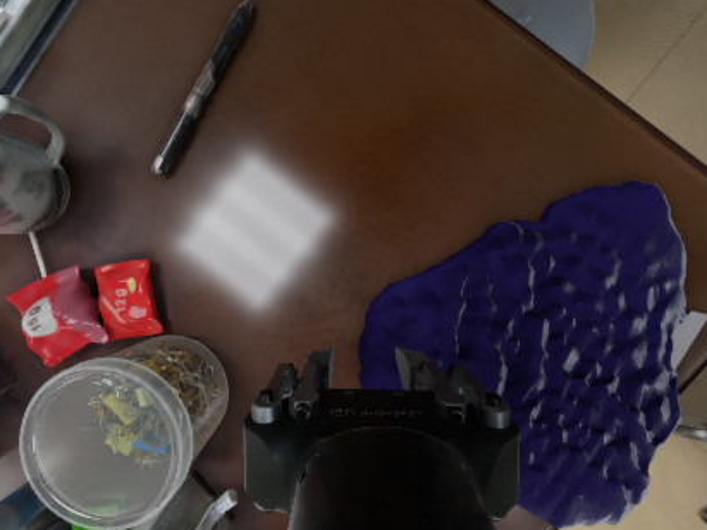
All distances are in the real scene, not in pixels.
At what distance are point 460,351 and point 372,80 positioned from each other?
213 mm

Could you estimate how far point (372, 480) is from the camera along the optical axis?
6.7 centimetres

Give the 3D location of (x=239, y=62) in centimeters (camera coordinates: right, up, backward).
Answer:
(-8.7, 15.4, -24.2)

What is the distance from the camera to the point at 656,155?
0.25m

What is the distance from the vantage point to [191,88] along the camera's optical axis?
0.24 metres

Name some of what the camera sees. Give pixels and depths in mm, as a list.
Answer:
- clear round jar (172, 365): 204 mm
- clear plastic container (76, 432): 177 mm
- white mug (9, 184): 190 mm

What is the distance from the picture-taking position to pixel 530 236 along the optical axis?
24.5 centimetres

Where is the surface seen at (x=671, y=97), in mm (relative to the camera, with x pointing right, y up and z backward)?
(901, 480, -982)

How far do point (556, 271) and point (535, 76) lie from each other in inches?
5.59

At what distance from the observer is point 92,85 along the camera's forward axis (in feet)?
0.79

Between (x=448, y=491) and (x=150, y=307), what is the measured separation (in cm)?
24.4

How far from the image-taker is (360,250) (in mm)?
250

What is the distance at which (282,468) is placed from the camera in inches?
3.76

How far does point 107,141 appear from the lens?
0.801ft

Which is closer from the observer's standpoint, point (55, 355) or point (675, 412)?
point (55, 355)

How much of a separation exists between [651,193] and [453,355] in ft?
0.59
